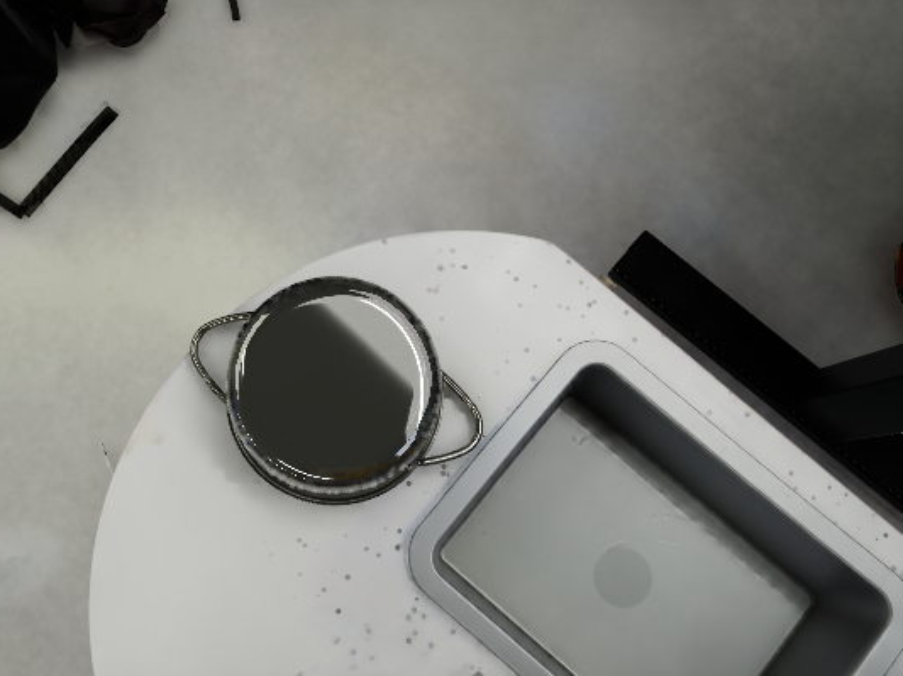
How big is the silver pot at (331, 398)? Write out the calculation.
Actual span ≈ 13.5 cm
Edge pixels: (288, 286), (385, 492)
Span in the image = √((385 − 288)² + (492 − 286)²) = 228 px
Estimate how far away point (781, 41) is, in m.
1.224
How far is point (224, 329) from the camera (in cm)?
56.3
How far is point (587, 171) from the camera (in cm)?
118.5
